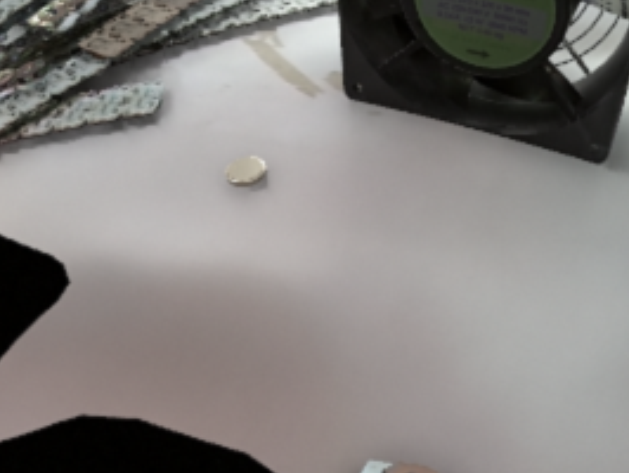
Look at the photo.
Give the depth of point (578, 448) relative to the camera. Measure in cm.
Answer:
15.5 cm
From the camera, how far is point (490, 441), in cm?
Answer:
16.0 cm
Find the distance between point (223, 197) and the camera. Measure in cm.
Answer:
24.2 cm
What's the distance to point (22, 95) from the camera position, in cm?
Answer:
30.2 cm
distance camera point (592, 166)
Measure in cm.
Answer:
23.6 cm
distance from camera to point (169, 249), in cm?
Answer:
22.5 cm
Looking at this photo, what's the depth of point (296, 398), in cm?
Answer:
17.7 cm
